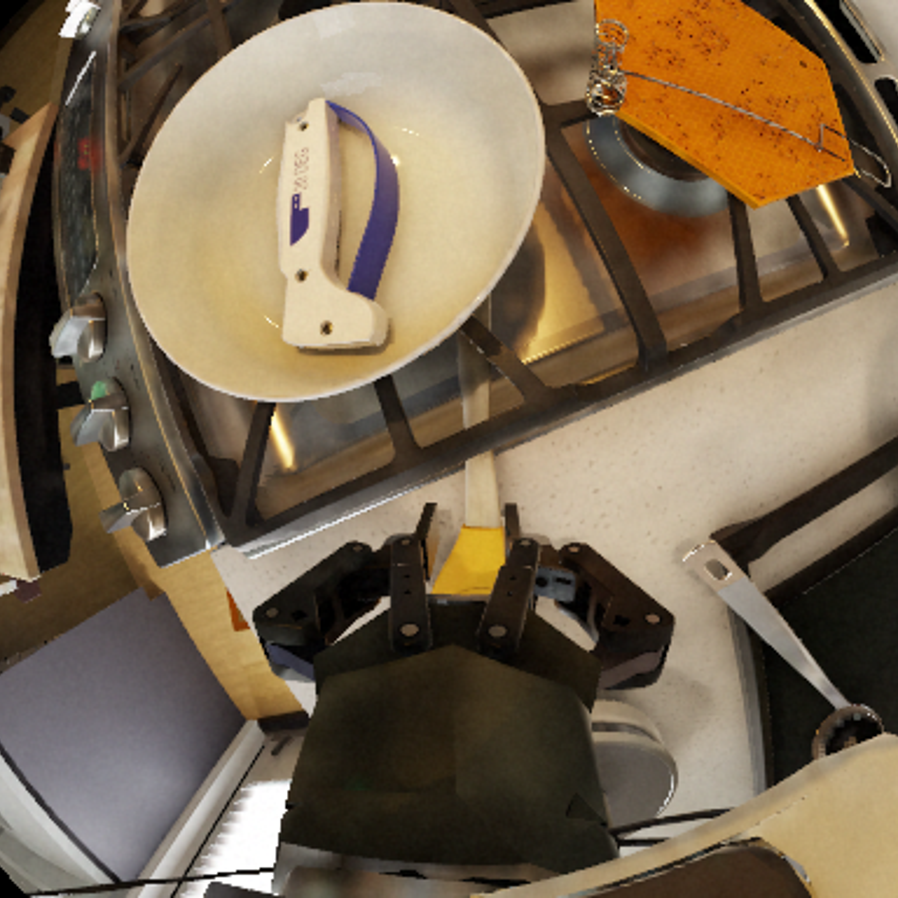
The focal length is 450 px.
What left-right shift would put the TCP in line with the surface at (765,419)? right by 185 mm
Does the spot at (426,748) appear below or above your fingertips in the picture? below
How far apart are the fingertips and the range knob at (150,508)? 212 mm
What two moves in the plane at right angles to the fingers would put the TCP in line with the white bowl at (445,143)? left by 13 mm and up by 189 mm
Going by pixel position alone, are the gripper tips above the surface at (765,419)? no
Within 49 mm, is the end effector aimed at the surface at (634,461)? no
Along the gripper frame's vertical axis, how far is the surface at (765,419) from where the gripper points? up by 42 mm
